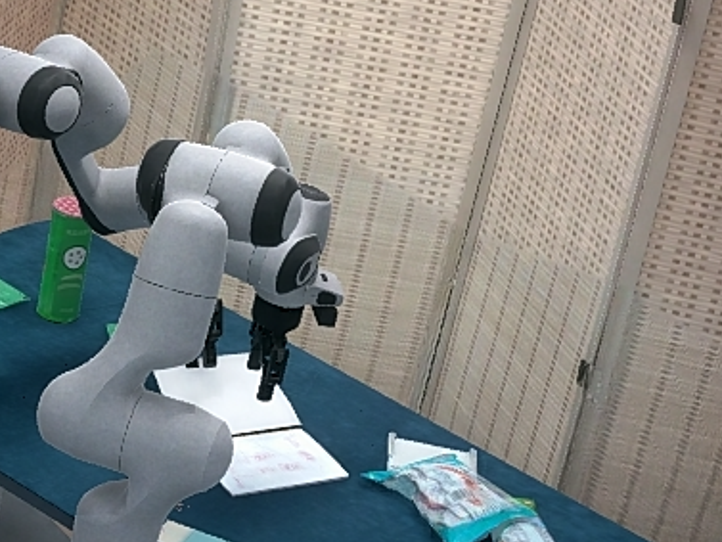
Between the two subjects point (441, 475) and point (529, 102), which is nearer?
point (441, 475)

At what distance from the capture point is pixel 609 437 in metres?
4.35

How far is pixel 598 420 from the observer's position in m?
4.33

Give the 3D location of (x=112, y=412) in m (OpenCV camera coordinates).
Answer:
(-0.312, 0.178, 3.372)

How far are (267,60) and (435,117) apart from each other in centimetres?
30.5

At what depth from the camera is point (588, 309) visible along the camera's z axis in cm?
432.0

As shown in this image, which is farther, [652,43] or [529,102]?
[529,102]

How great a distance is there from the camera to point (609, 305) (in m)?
4.26

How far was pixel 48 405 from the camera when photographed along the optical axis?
3391 millimetres

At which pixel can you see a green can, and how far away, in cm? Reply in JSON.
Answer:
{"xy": [64, 271], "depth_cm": 432.1}

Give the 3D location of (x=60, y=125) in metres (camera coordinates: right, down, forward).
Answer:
(-0.416, -0.201, 3.721)

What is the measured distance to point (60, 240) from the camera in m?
4.30

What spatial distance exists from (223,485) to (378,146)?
2.758ft

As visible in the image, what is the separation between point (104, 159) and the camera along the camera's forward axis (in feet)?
15.97

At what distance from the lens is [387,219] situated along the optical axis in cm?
467.3

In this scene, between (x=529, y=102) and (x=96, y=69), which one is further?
(x=529, y=102)

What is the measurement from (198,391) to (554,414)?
2.045 ft

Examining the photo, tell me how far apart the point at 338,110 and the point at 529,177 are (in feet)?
1.16
